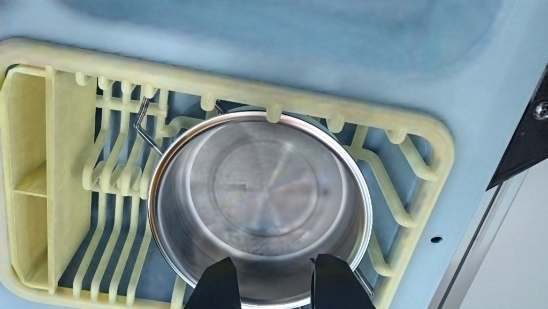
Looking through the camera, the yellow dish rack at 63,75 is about 20.2 cm away.
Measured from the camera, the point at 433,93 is 20.6 cm away.
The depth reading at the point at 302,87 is 20.4 cm.
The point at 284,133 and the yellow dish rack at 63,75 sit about 10.0 cm from each other.
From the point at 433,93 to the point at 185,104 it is 12.1 cm.
